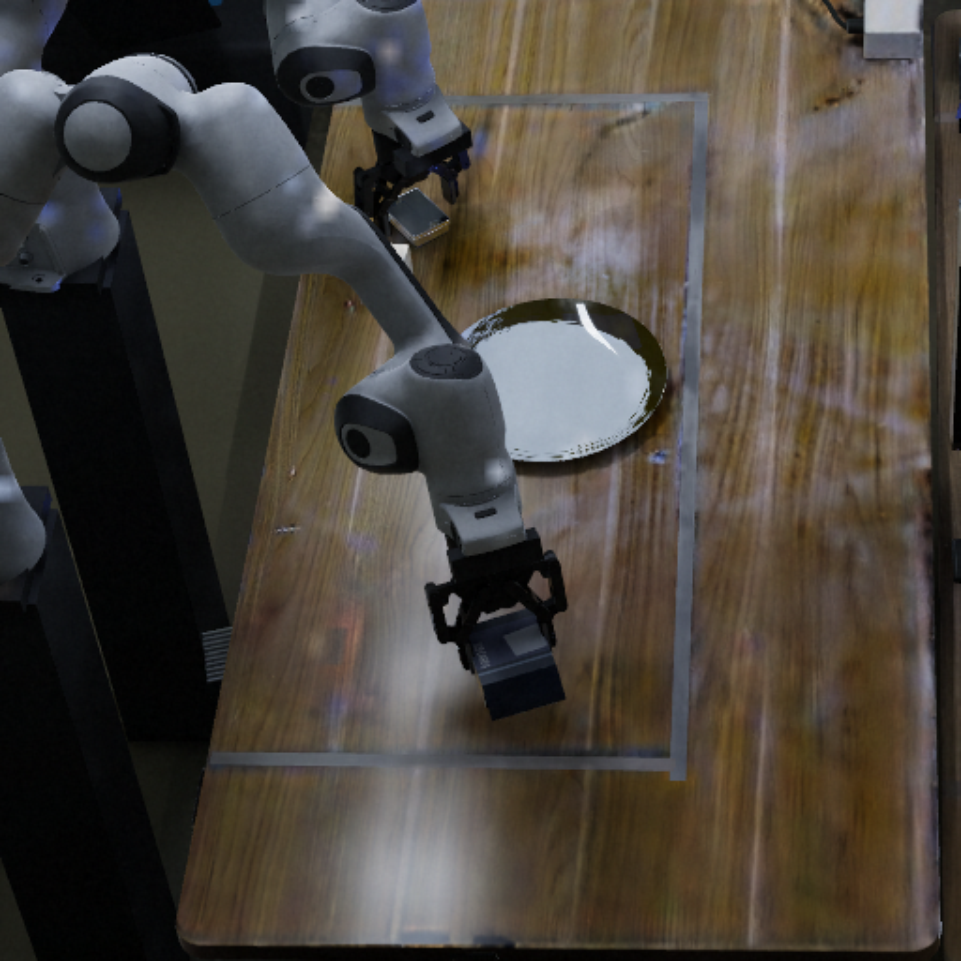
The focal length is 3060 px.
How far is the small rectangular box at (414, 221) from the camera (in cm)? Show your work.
Actual size ≈ 5.6 cm
Edge pixels: (401, 235), (434, 202)
Apparent size = √((434 - 401)² + (235 - 202)²) = 47 px
Distance from the camera = focal length × actual size / apparent size = 3060 × 5.6 / 47 = 364.6 cm
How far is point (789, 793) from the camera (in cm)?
302.1
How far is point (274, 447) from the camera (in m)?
3.43
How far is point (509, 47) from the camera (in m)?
3.88
